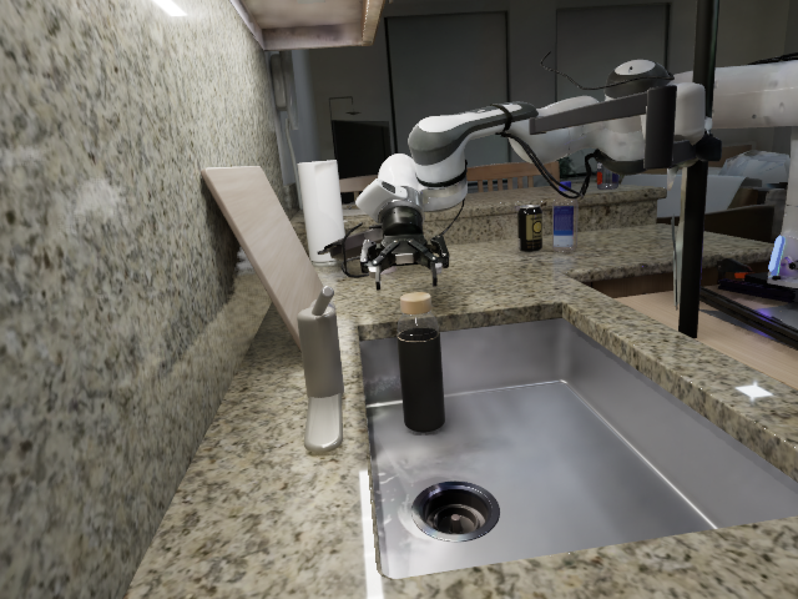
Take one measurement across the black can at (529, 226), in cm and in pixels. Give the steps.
Actual size ~ 12.9 cm
Edges: (529, 204), (529, 253)
Size in the image = 253 - 204 = 49 px
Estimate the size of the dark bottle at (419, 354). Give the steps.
Actual size ~ 20.1 cm
Edges: (416, 314), (426, 431)
Size in the image = sqrt((426 - 416)**2 + (431 - 314)**2) = 117 px
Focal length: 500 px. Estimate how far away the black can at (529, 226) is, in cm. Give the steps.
Depth = focal length * actual size / size in the image = 500 * 12.9 / 49 = 131.6 cm
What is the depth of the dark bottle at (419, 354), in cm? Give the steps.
Depth = focal length * actual size / size in the image = 500 * 20.1 / 117 = 85.9 cm
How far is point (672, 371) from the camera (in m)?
0.608
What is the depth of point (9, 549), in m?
0.243
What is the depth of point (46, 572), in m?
0.268
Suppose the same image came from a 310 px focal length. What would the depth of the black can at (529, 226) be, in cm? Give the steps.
Depth = focal length * actual size / size in the image = 310 * 12.9 / 49 = 81.6 cm
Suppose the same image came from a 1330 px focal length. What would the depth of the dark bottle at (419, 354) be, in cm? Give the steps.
Depth = focal length * actual size / size in the image = 1330 * 20.1 / 117 = 228.5 cm
